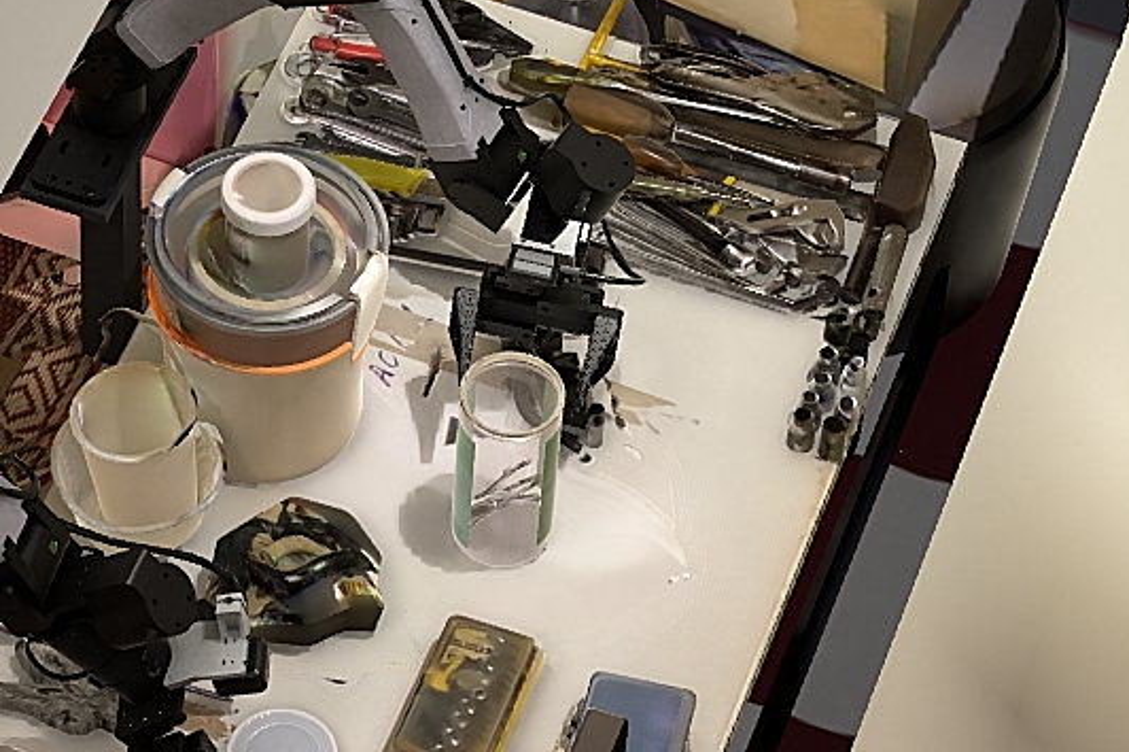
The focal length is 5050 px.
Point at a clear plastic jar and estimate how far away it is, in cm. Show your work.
Position in the image: (495, 479)
Endpoints: (456, 456), (558, 462)
Apparent size = √((558 − 456)² + (462 − 456)²) = 102 px
Physical size ≈ 8.2 cm
Distance from the camera = focal length × physical size ÷ apparent size = 5050 × 8.2 ÷ 102 = 406.0 cm
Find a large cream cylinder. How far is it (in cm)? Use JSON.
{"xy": [313, 374], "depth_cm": 409.0}
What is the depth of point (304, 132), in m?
4.445
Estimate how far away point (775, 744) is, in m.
4.457
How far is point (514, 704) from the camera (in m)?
4.046
